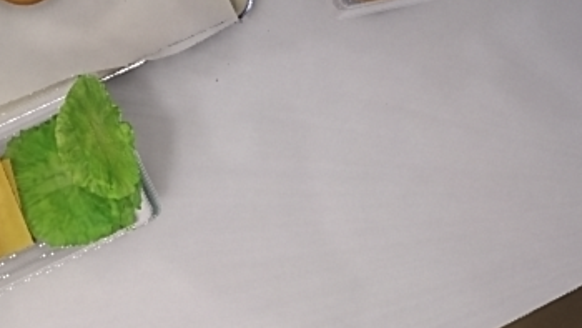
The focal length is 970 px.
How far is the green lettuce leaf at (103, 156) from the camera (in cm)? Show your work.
Physical span ≈ 10.1 cm
Endpoints: (66, 96), (127, 195)
Span in the image = √((127 - 66)² + (195 - 96)²) = 116 px
Distance from the camera = focal length × physical span / span in the image = 970 × 10.1 / 116 = 84.5 cm
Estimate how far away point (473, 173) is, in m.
0.928
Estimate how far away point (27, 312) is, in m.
0.868
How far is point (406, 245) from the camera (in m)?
0.915
